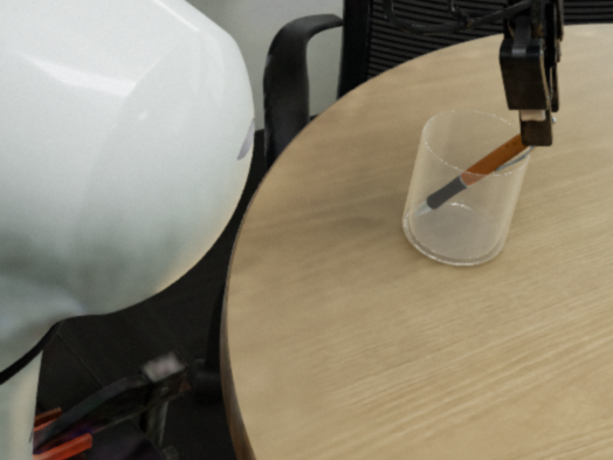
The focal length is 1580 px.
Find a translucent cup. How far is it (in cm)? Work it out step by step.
Location: (440, 183)
Edges: (448, 264), (483, 112)
Span in pixels = sqrt((483 - 448)**2 + (264 - 112)**2) = 156 px
Real span ~ 11.8 cm
Distance = focal length * real span / span in pixels = 1580 * 11.8 / 156 = 119.5 cm
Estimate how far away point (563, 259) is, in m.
1.212
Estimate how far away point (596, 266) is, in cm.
121.2
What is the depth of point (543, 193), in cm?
127.3
